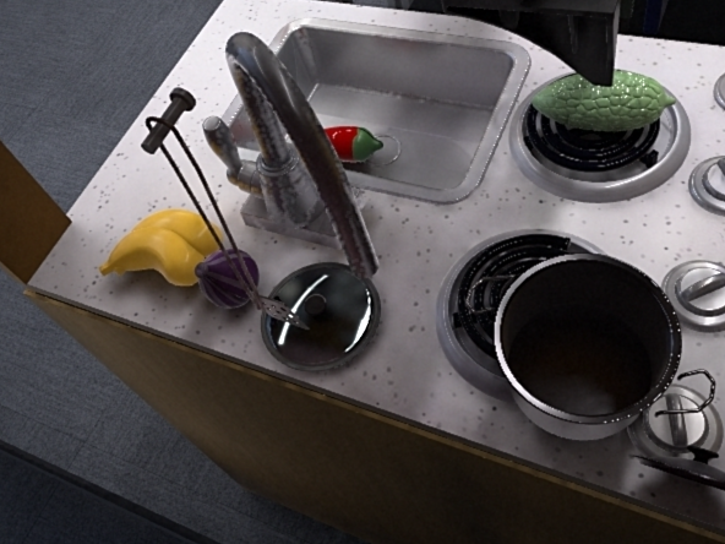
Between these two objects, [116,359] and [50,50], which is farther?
[50,50]

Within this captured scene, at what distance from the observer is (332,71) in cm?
74.1

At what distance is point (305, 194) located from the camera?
1.765 ft

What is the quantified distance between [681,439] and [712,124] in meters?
0.26

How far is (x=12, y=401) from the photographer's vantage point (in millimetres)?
1242

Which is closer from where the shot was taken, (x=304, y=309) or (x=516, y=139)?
(x=304, y=309)

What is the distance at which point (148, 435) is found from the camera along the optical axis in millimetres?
1157

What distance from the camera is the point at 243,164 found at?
0.56m

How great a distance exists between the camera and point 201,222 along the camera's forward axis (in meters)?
0.56

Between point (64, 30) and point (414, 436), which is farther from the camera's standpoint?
point (64, 30)

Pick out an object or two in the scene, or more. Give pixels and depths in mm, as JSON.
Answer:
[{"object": "tall pot", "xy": [597, 352], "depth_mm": 457}, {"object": "green bitter melon", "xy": [619, 102], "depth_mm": 516}, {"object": "tap spout", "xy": [266, 80], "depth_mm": 372}]

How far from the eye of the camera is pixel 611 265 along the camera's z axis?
0.41 metres

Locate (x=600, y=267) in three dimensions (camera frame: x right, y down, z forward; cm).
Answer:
(13.2, -0.2, 41.3)

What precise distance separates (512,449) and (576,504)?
0.193ft

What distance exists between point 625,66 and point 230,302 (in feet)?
1.21

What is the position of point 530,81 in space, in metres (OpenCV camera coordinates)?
(0.140, -0.158, 0.614)

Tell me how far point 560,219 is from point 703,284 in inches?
4.30

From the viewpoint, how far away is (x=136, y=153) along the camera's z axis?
0.66 metres
